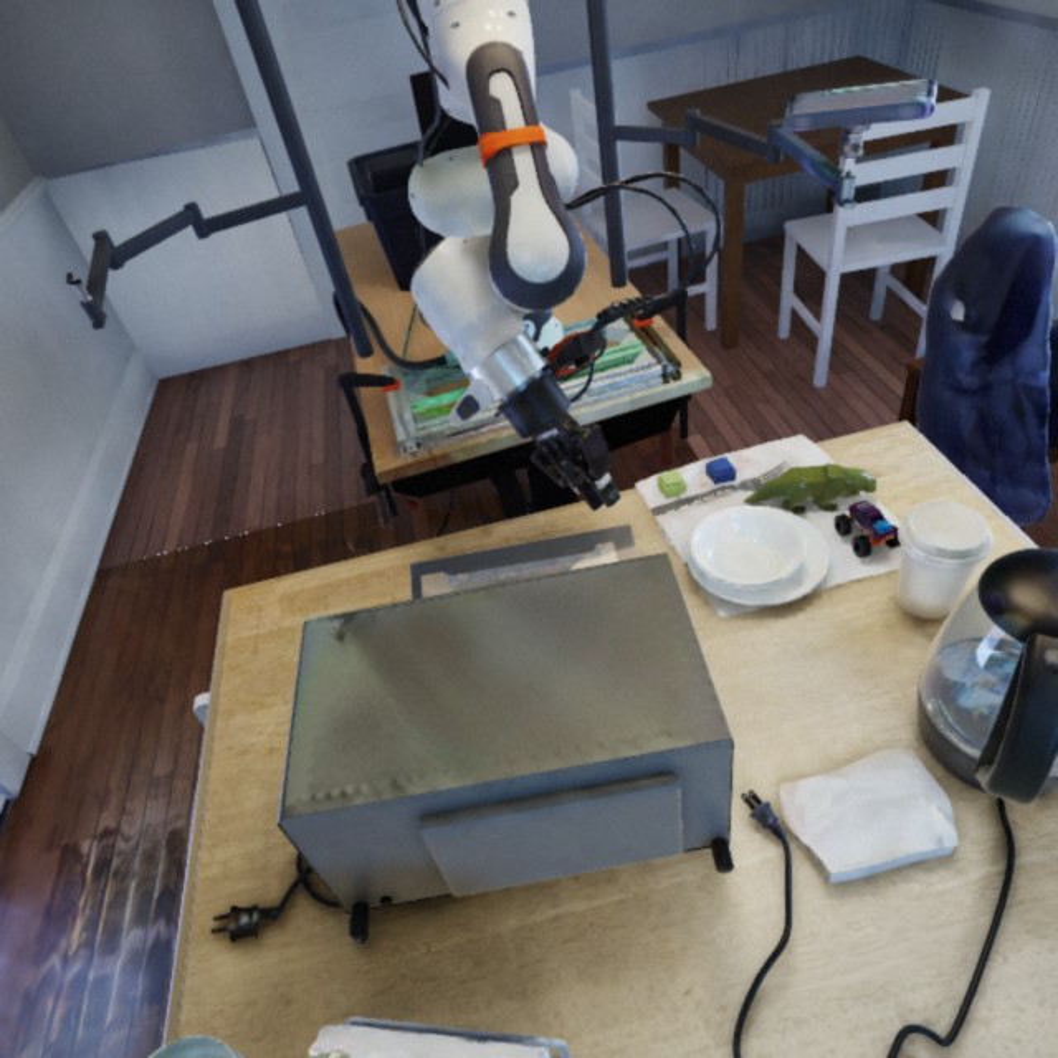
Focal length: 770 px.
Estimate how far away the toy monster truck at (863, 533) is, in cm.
89.5
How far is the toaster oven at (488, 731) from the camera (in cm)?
61.5
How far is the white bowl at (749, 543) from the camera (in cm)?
90.4
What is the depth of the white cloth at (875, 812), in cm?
71.1
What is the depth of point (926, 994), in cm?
61.7
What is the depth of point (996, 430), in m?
1.447
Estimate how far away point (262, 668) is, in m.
0.973
